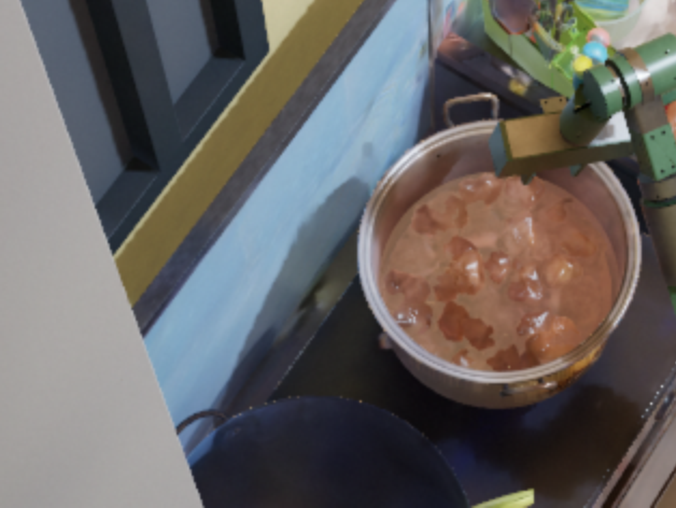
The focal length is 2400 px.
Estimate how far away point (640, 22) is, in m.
2.929
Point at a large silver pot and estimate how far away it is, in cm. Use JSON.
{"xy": [599, 280], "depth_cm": 267.5}
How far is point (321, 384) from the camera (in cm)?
272.2
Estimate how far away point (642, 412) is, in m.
2.724
